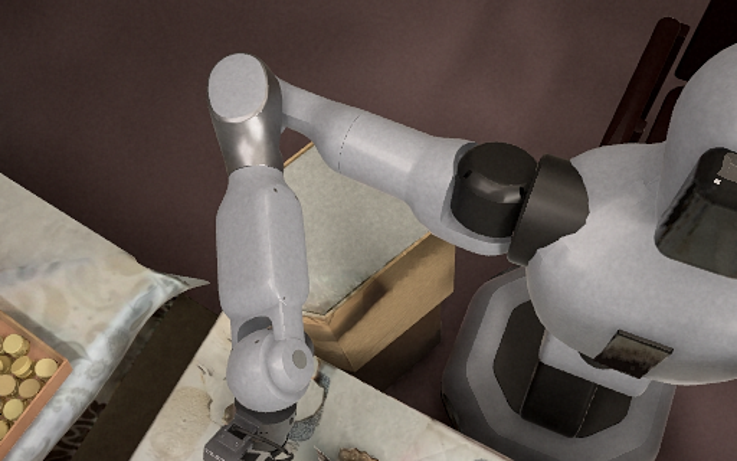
Prompt: Which is closer: the surface at (494, 235), the surface at (313, 247)? Tell me briefly.
Response: Going with the surface at (494, 235).

Prompt: Which is closer: the surface at (497, 180), the surface at (534, 336)? Tell me briefly.
Response: Going with the surface at (497, 180).

Prompt: Which is closer: the surface at (550, 281), the surface at (572, 369)? Tell me briefly.
Response: Going with the surface at (550, 281).

Prompt: Would the surface at (353, 200) be more than 300cm from the camera in this shot?
Response: No.

Prompt: Please determine how far apart the surface at (313, 247) and the surface at (497, 180) are. A rough figure will do. Tell me briefly.
Response: Looks like 46cm.

Prompt: How distant is the surface at (550, 281) from the surface at (572, 369)? A rough figure will do. Answer in a sentence.
Response: It comes to 41cm.

